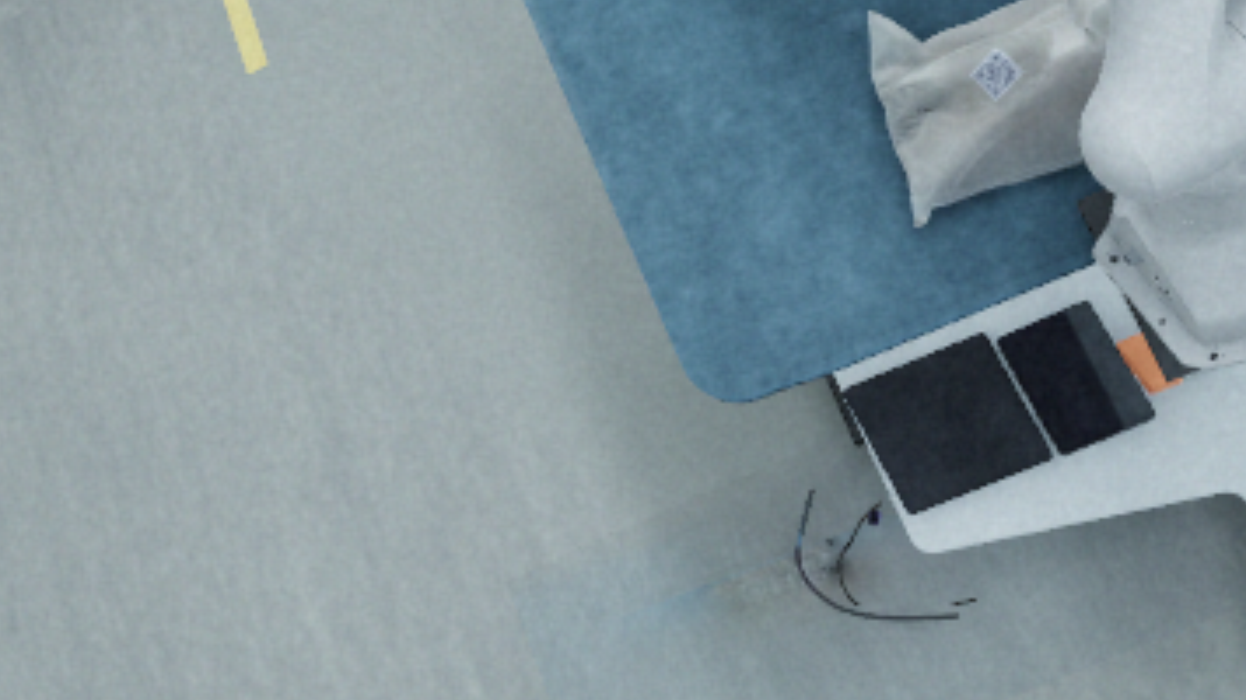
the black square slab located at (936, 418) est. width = 0.2 m.
